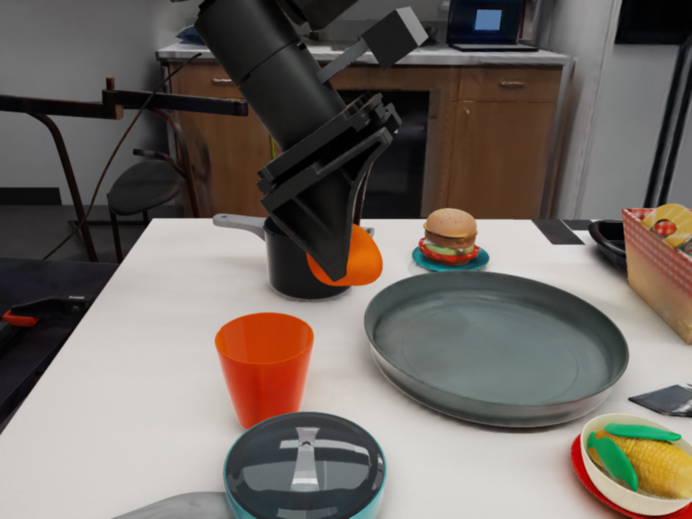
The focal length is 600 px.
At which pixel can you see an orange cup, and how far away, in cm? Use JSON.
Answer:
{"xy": [267, 359], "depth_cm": 52.0}

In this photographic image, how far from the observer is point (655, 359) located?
0.60m

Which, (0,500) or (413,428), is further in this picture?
(413,428)

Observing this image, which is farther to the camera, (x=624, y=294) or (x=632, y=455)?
(x=624, y=294)

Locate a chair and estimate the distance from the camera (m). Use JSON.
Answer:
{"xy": [157, 177], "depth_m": 2.177}

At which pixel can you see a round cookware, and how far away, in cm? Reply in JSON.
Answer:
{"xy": [265, 476], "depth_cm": 40.0}

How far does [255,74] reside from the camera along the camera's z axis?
39.6 cm

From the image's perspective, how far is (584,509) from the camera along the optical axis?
423mm

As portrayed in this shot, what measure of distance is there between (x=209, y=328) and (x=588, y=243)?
1.870 feet

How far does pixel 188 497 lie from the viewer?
0.39 metres

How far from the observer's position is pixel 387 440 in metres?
0.48

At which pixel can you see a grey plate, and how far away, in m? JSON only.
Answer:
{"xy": [430, 322], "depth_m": 0.646}

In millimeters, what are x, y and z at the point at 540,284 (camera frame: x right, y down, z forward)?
(219, 28, 670)

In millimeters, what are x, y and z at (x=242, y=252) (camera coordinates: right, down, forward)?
(-143, -10, 824)

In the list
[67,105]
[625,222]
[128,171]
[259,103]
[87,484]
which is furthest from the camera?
[128,171]

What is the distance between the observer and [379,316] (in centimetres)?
63.0

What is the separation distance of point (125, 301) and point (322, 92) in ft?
1.32

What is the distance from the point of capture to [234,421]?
501 millimetres

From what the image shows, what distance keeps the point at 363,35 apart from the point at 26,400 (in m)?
0.42

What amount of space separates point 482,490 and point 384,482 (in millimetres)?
82

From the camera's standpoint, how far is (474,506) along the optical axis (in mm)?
423
